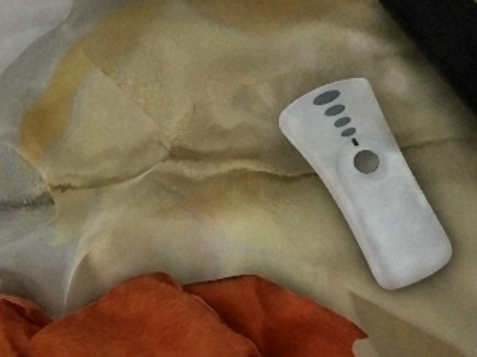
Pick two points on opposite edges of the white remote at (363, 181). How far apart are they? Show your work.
Real size ≈ 13.2 cm
Opposite edges: (315, 88), (414, 281)
Size in pixels = √((414 − 315)² + (281 − 88)²) = 217 px
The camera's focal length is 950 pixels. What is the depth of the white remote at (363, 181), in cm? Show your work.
Depth = focal length × real size / size in pixels = 950 × 13.2 / 217 = 57.8 cm
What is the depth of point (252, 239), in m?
0.570
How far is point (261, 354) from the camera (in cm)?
53.0
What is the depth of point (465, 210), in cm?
55.3
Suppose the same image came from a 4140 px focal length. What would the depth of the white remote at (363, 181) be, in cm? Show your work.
Depth = focal length × real size / size in pixels = 4140 × 13.2 / 217 = 251.8 cm
